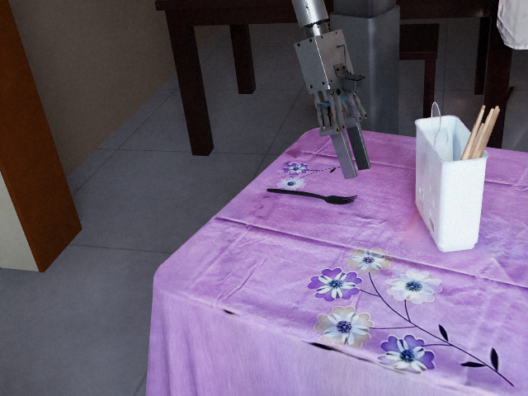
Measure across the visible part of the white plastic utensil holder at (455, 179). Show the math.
Real size ~ 21.6 cm
Edge pixels: (451, 115), (453, 250)
Size in pixels = sqrt((453 - 451)**2 + (250 - 115)**2) = 135 px
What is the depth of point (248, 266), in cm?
93.7
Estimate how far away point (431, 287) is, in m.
0.85
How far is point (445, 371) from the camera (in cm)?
71.7
